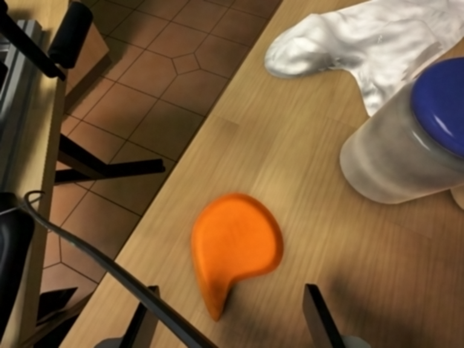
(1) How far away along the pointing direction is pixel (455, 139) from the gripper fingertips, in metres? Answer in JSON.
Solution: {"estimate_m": 0.005}
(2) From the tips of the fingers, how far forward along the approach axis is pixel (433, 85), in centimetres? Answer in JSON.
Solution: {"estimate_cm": 2.4}
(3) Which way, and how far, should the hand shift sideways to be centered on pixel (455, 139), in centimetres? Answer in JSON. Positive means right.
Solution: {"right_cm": 12.2}
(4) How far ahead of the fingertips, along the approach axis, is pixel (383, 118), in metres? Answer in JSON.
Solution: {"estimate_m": 0.048}
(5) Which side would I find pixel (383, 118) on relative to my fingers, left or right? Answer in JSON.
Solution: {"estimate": "right"}
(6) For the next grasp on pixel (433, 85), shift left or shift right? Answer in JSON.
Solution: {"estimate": "right"}
